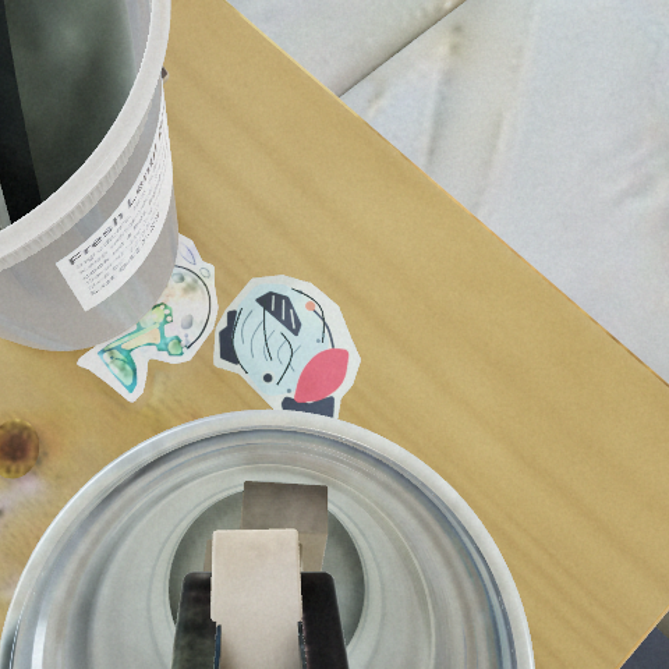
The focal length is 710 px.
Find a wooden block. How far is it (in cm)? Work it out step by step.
Position in the image: (240, 590)
Opposite edges: (210, 599), (301, 599)
Apparent size = 301 - 210 = 91 px
Real size ≈ 1.4 cm
Distance = focal length * real size / apparent size = 710 * 1.4 / 91 = 10.9 cm
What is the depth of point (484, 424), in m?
0.260
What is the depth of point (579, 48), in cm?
90.3
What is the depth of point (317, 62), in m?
0.945
